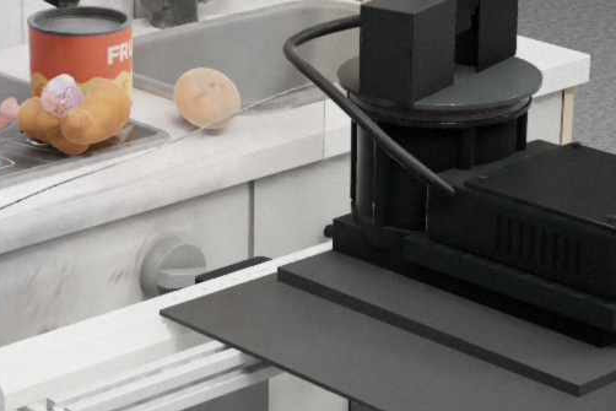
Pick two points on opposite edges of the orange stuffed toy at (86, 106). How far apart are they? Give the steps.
Actual size ≈ 6.3 cm
Opposite edges: (27, 133), (125, 89)
Size in pixels = √((125 − 27)² + (133 − 89)²) = 107 px
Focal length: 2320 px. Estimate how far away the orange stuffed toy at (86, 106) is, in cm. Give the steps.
Distance = focal length × actual size ÷ size in pixels = 2320 × 6.3 ÷ 107 = 136.6 cm
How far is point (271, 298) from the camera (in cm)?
118.1
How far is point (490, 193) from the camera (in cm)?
113.4
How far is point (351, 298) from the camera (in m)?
1.166
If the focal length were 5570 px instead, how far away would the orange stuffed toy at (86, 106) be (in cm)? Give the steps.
Distance = focal length × actual size ÷ size in pixels = 5570 × 6.3 ÷ 107 = 328.0 cm
